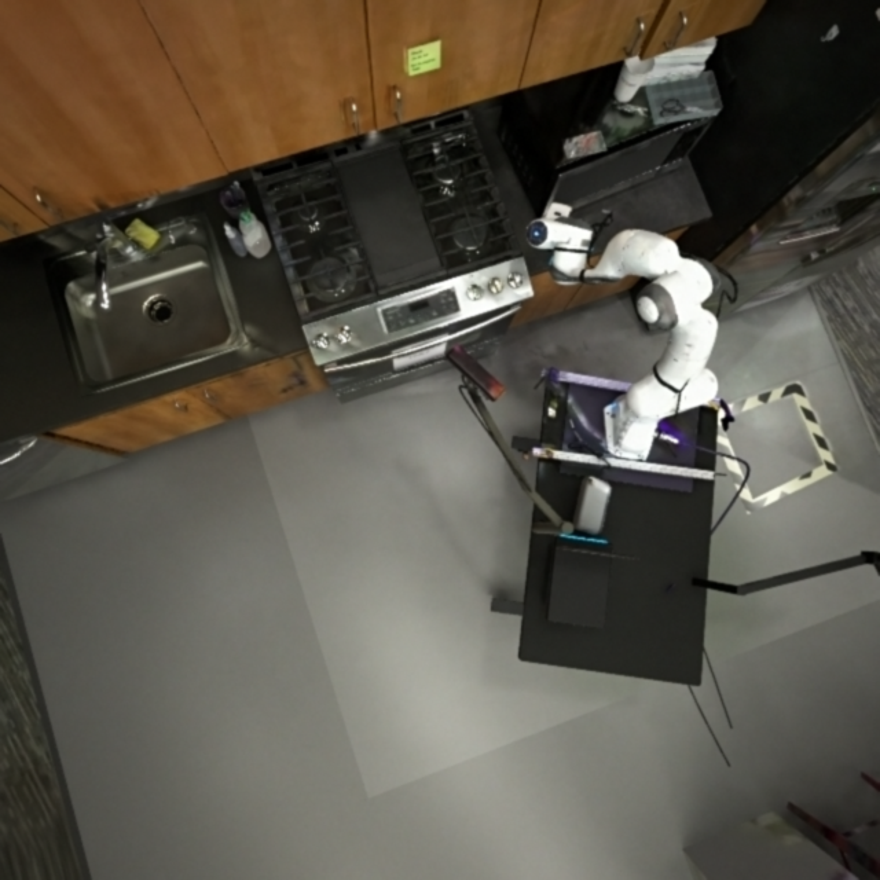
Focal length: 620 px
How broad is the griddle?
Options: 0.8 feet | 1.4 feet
0.8 feet
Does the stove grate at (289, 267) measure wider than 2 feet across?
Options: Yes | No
No
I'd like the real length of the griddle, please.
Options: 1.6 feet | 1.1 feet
1.6 feet
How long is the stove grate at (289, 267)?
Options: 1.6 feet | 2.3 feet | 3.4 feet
1.6 feet
